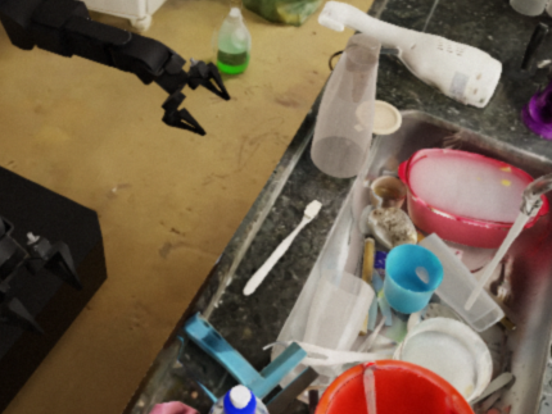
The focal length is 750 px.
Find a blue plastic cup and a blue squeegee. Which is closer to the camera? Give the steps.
Blue plastic cup: pixel (403, 259), depth ≈ 115.5 cm
Blue squeegee: pixel (274, 374), depth ≈ 89.7 cm
Depths: 89.7 < 115.5
Closer to the camera: blue squeegee
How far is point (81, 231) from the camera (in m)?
2.038
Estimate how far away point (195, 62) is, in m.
1.431
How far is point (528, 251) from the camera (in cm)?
125.1
